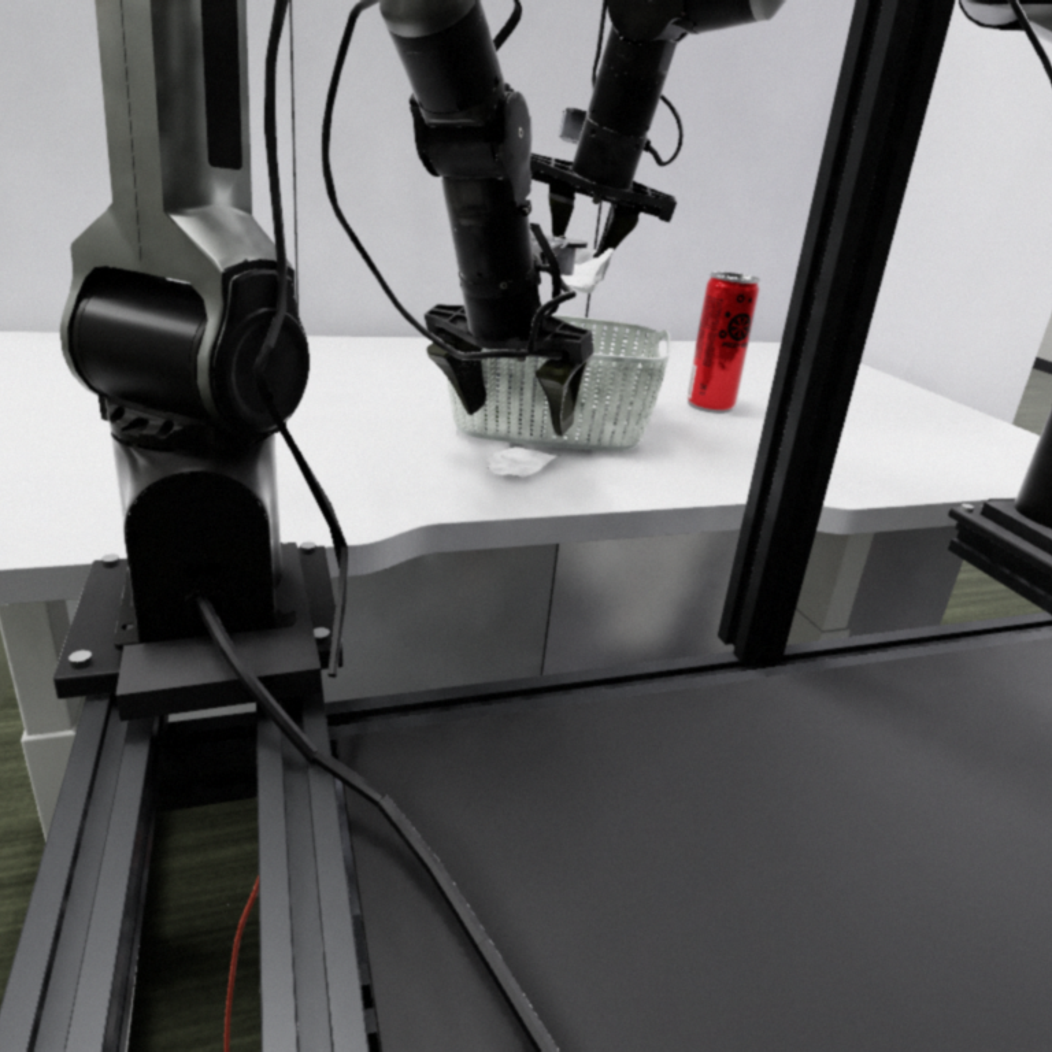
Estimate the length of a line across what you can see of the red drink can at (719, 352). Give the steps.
Physical size ≈ 15.5 cm
Edge pixels: (708, 412), (735, 272)
Size in pixels = √((735 − 708)² + (412 − 272)²) = 143 px
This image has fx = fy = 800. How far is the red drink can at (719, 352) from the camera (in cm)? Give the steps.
Distance = focal length × physical size ÷ size in pixels = 800 × 15.5 ÷ 143 = 86.7 cm
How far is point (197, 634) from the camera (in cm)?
37.0
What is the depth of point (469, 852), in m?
0.332
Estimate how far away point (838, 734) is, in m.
0.424
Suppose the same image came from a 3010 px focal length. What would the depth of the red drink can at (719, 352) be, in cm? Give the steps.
Distance = focal length × physical size ÷ size in pixels = 3010 × 15.5 ÷ 143 = 326.3 cm
